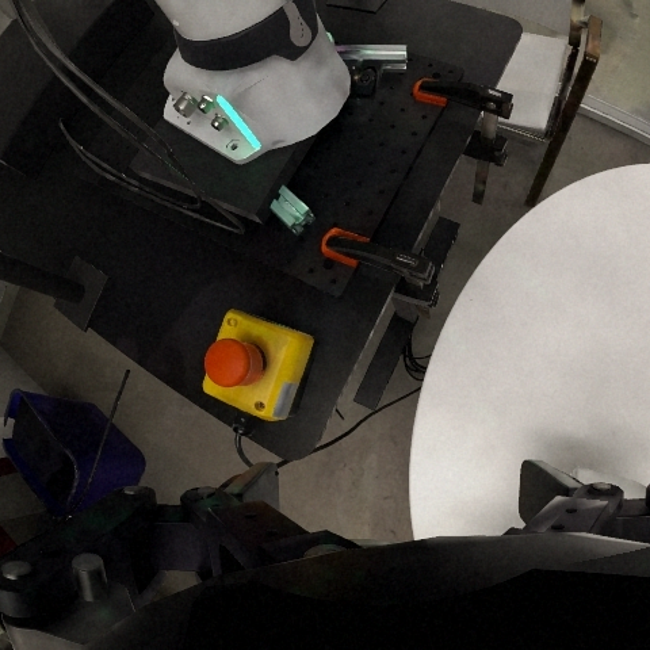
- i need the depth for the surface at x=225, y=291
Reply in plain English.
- Around 41.6 cm.
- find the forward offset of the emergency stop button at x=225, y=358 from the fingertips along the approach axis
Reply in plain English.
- Something like 14.3 cm.
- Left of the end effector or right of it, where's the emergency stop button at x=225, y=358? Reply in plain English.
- Going by the photo, left.
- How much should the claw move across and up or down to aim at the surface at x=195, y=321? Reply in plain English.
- 20.2 cm to the left and 7.9 cm up should do it.
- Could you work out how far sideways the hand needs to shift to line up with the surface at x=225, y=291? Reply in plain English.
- Approximately 16.8 cm to the left.
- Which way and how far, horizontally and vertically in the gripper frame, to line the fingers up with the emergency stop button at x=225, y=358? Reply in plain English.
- The sideways and vertical offset from the gripper's axis to the emergency stop button at x=225, y=358 is 12.1 cm to the left and 4.4 cm up.
